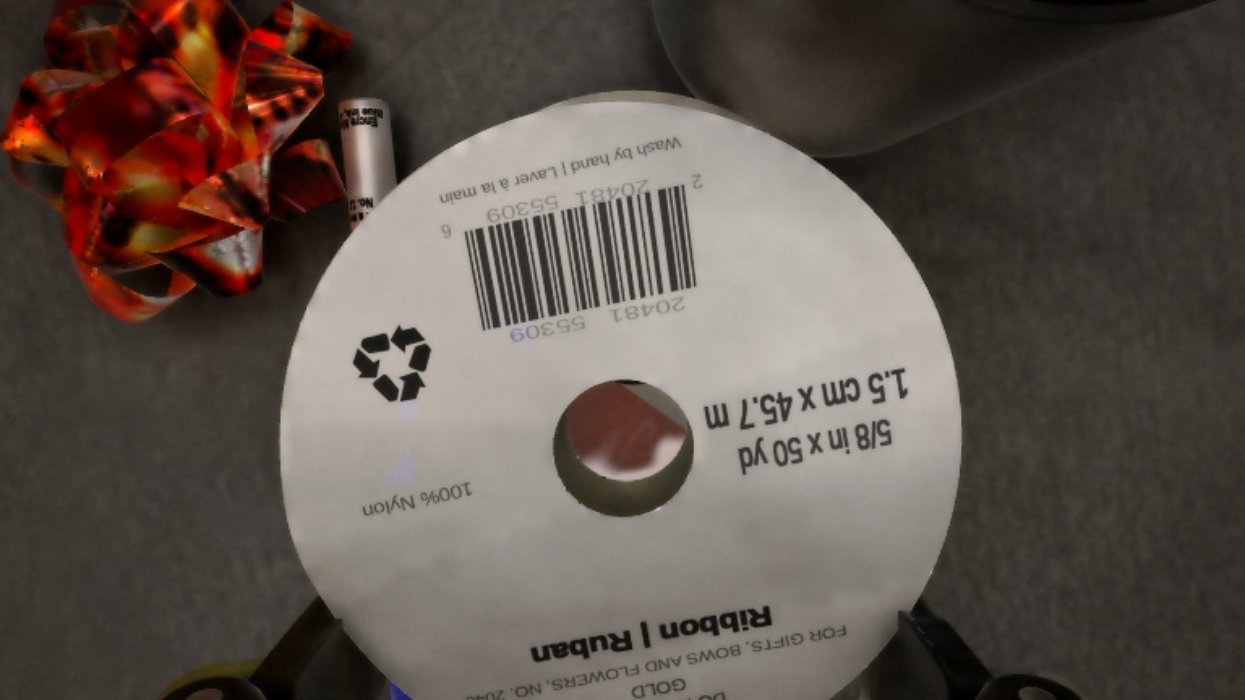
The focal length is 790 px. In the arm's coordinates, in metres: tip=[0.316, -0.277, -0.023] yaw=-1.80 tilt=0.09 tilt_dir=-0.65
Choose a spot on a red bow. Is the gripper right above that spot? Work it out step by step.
Red bow: pixel (190, 101)
Spot straight below the gripper: (619, 558)
Offset right in the picture ≈ -0.081 m
Offset up in the picture ≈ 0.092 m
Picture right, in the arm's axes = (cos(yaw), sin(yaw)) = (cos(-1.80), sin(-1.80)) = (-0.227, -0.974)
Picture up, in the arm's axes = (-sin(yaw), cos(yaw)) = (0.974, -0.227)
Move = offset right × picture right + offset up × picture up = -0.081 × (-0.227, -0.974) + 0.092 × (0.974, -0.227) = (0.108, 0.058) m
Goal = tip + move = (0.316, -0.277) + (0.108, 0.058) = (0.424, -0.219) m
Distance to move = √(0.108² + 0.058²) = 0.123 m
Lined up (within 0.02 m)? 0.123 ≥ 0.02, so no
